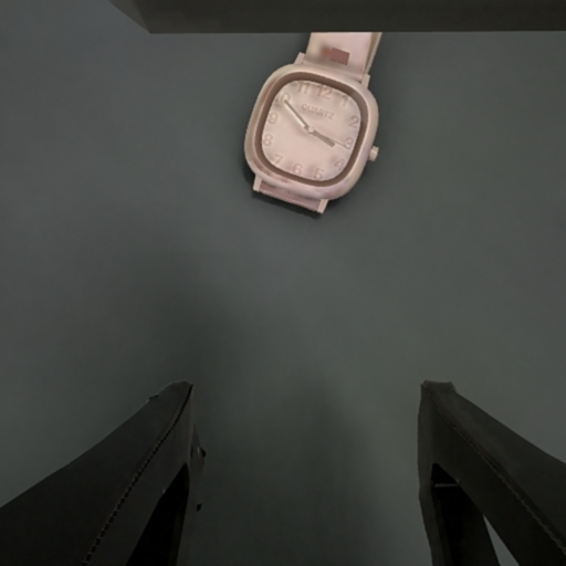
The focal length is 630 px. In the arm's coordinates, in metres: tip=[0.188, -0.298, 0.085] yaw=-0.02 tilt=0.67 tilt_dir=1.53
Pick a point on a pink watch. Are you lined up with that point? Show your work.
Pink watch: at (296, 153)
Where the gripper would land if lowered straight down: (294, 407)
Error right in the image ≈ 0.000 m
Error up in the image ≈ 0.067 m
Image right, in the arm's axes = (cos(yaw), sin(yaw)) = (cos(-0.02), sin(-0.02)) = (1.000, -0.020)
Image up, in the arm's axes = (-sin(yaw), cos(yaw)) = (0.020, 1.000)
Move = error right × image right + error up × image up = 0.000 × (1.000, -0.020) + 0.067 × (0.020, 1.000) = (0.001, 0.067) m
Target = tip + move = (0.188, -0.298) + (0.001, 0.067) = (0.189, -0.231) m
Distance to move = √(0.001² + 0.067²) = 0.067 m
Lined up (within 0.02 m)? 0.067 ≥ 0.02, so no
